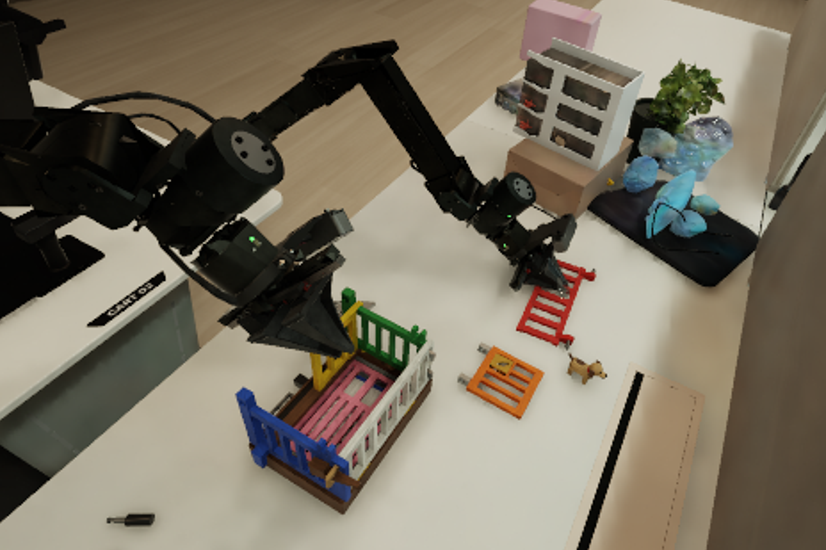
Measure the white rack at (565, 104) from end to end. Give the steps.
Physical size ≈ 21.8 cm
Opposite edges: (523, 84), (628, 124)
Apparent size = √((628 − 523)² + (124 − 84)²) = 112 px
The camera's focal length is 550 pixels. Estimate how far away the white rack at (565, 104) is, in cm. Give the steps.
Distance from the camera = focal length × physical size ÷ apparent size = 550 × 21.8 ÷ 112 = 107.1 cm
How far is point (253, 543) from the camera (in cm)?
60.5
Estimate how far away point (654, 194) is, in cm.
116.8
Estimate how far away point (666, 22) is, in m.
2.060
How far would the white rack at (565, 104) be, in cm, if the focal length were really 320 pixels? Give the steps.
Distance from the camera = focal length × physical size ÷ apparent size = 320 × 21.8 ÷ 112 = 62.3 cm
